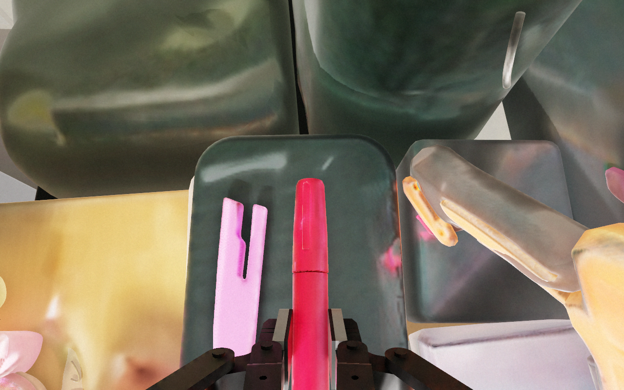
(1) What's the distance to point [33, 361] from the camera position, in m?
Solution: 0.344m
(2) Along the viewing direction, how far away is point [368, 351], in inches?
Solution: 10.3in
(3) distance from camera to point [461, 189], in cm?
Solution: 24.0cm
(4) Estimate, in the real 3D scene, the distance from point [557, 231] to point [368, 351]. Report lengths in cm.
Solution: 13.3cm
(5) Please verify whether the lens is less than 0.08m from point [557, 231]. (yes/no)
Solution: no
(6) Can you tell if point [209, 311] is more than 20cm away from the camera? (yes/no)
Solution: yes
